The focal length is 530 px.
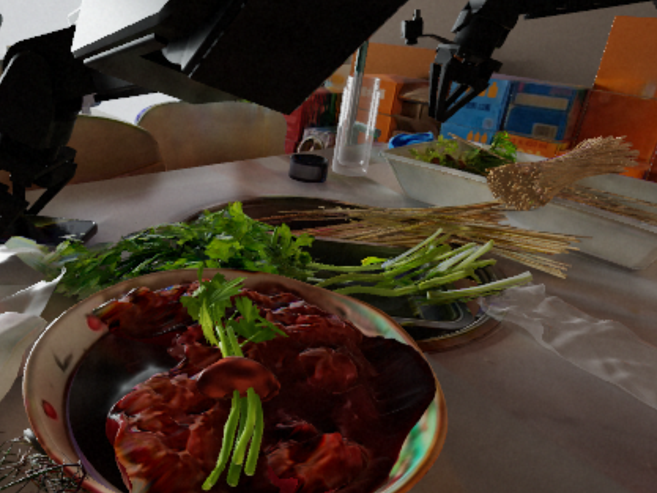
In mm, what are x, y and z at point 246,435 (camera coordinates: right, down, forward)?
(-40, 89, 252)

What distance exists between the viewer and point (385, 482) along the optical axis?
269mm

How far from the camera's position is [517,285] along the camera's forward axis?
56.7 cm

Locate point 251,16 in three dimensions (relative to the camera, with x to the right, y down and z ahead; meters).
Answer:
(-0.033, -0.095, 0.212)

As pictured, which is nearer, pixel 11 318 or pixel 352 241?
pixel 11 318

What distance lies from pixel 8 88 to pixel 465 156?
28.13 inches

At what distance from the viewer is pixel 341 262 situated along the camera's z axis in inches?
26.33

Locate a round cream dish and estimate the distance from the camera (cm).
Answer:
(55, 366), 29.6 cm

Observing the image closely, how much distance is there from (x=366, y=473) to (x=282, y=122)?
3.109 feet

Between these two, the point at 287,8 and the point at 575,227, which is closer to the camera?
the point at 287,8

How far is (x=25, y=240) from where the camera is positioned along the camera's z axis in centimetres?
43.6

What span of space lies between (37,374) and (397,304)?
44.1 cm

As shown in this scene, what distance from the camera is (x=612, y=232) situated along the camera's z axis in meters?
0.68

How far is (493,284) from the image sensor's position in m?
0.57

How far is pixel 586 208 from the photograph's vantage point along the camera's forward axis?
2.218 feet

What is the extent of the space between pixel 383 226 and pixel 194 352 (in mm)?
433

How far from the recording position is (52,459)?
0.22 m
